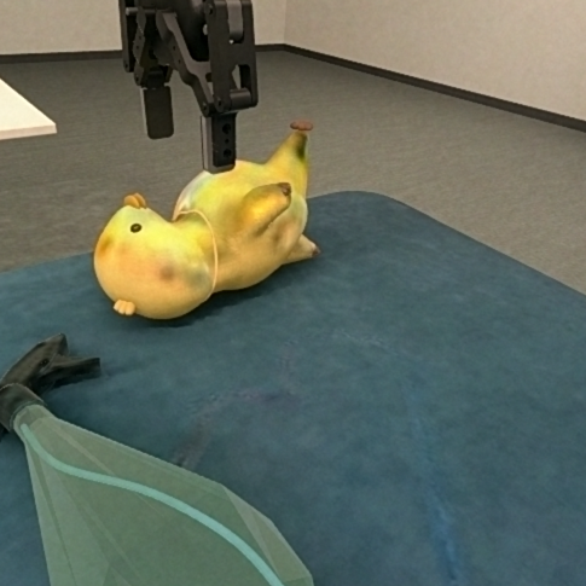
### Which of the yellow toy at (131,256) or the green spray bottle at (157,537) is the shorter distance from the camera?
the green spray bottle

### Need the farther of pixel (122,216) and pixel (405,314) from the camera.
pixel (405,314)

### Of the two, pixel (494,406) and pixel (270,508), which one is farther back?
pixel (494,406)

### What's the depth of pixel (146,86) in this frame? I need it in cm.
39cm

